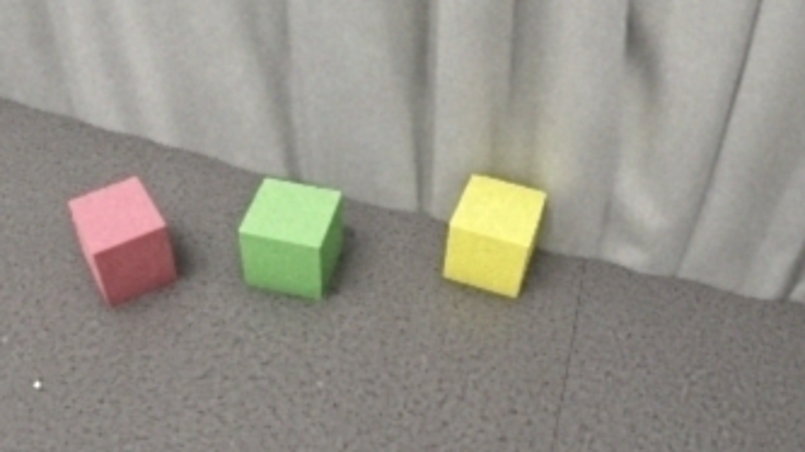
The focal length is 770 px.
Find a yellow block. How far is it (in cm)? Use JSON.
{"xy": [482, 221], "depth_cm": 48.8}
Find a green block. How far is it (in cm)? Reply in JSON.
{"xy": [310, 228], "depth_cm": 48.1}
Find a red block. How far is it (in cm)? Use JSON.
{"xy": [126, 213], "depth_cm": 48.3}
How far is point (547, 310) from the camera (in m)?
0.494
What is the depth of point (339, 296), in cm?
50.4
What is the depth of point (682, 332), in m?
0.476
